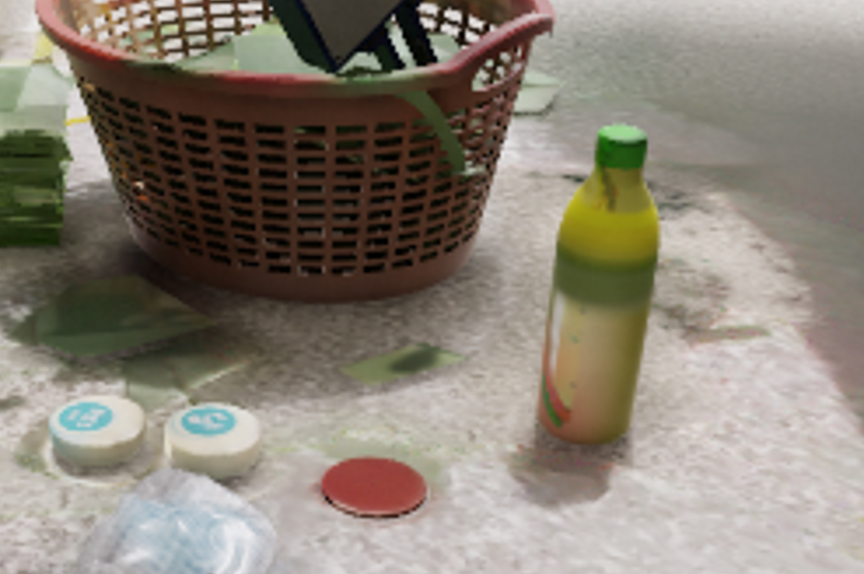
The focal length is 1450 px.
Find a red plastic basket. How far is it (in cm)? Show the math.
Pixel: (519, 5)
Edge pixels: (81, 98), (503, 145)
Apparent size = √((503 - 81)² + (145 - 98)²) = 425 px
Real size ≈ 36.4 cm
Distance = focal length × real size / apparent size = 1450 × 36.4 / 425 = 124.2 cm
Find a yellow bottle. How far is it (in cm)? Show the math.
Pixel: (613, 229)
Edge pixels: (579, 443), (618, 168)
Apparent size = √((618 - 579)² + (443 - 168)²) = 278 px
Real size ≈ 20.4 cm
Distance = focal length × real size / apparent size = 1450 × 20.4 / 278 = 106.4 cm
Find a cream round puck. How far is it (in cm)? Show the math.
Pixel: (106, 428)
Edge pixels: (49, 430), (146, 430)
Apparent size = 146 - 49 = 97 px
Real size ≈ 6.9 cm
Distance = focal length × real size / apparent size = 1450 × 6.9 / 97 = 103.1 cm
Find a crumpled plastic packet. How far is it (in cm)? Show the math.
Pixel: (141, 568)
Edge pixels: (80, 552), (269, 523)
Apparent size = √((269 - 80)² + (552 - 523)²) = 191 px
Real size ≈ 12.4 cm
Distance = focal length × real size / apparent size = 1450 × 12.4 / 191 = 94.1 cm
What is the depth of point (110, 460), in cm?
102.0
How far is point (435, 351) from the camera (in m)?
1.170
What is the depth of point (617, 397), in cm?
103.2
